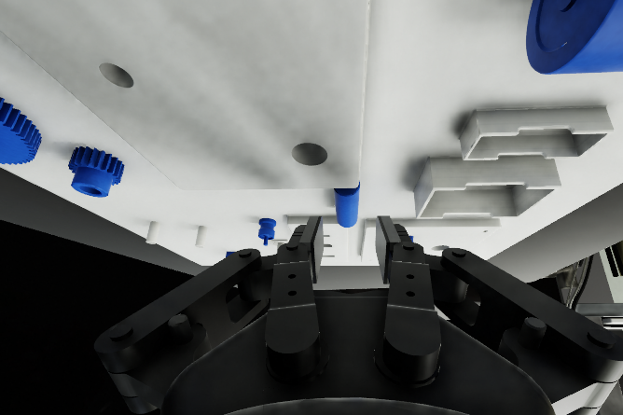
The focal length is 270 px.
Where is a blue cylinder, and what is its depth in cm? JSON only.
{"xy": [344, 217], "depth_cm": 19.0}
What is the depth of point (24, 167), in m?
0.166
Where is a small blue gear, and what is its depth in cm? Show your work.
Location: (101, 165)
Endpoints: (87, 194), (102, 150)
Apparent span = sqrt((102 - 87)^2 + (194 - 150)^2) = 46 px
True span ≈ 2.7 cm
Distance from the camera = focal length * true span / apparent span = 270 * 2.7 / 46 = 15.8 cm
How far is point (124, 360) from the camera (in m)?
0.069
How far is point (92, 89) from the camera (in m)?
0.097
